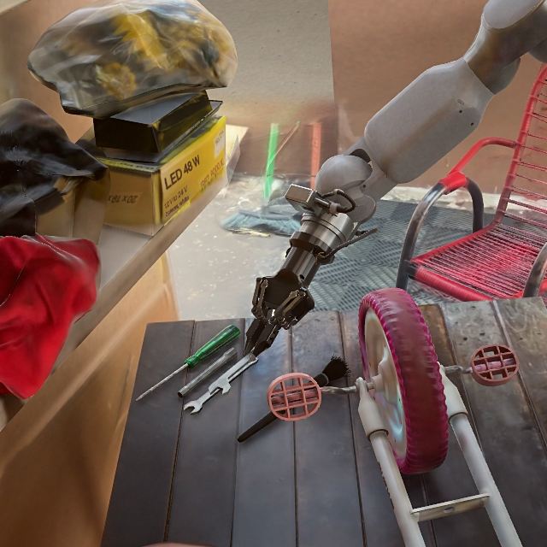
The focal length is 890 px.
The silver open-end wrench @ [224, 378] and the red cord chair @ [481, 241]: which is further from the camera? I'd go with the red cord chair.
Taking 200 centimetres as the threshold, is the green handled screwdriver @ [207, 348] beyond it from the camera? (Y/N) N
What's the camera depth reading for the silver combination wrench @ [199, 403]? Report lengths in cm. It's about 125 centimetres away.
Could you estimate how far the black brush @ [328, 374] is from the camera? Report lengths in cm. Somewhere near 125 centimetres.
